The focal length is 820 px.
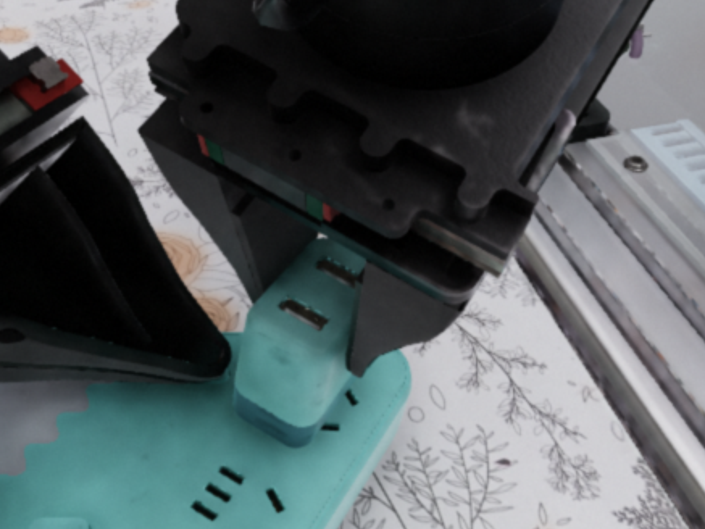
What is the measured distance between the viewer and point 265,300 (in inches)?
8.43

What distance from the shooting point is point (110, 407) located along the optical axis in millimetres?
238

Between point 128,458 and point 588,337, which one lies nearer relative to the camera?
point 128,458

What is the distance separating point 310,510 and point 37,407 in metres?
0.082

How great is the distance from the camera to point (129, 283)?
0.757 ft

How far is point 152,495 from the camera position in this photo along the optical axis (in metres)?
0.222

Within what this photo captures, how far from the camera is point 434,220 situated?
147 millimetres

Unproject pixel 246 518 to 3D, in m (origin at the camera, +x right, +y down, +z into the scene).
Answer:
(-0.029, 0.068, 0.222)

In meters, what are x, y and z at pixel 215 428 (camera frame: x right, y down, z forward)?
(-0.040, 0.047, 0.239)

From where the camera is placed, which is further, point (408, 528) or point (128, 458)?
point (408, 528)

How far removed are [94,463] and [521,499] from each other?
0.133m

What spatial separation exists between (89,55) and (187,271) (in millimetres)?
203

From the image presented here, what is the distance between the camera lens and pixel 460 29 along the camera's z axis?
0.446 ft

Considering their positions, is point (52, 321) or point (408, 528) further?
point (408, 528)

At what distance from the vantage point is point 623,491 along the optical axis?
0.266m

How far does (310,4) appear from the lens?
12.0cm

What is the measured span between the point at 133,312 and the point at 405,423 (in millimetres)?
107

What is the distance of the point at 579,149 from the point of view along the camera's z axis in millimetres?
416

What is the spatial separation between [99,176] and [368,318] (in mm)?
89

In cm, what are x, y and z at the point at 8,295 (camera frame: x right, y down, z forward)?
(-8.3, 0.8, 20.1)

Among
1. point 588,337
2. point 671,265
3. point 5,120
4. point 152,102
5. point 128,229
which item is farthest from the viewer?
point 152,102

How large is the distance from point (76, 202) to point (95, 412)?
6.0 cm

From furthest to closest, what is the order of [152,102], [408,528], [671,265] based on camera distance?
1. [152,102]
2. [671,265]
3. [408,528]
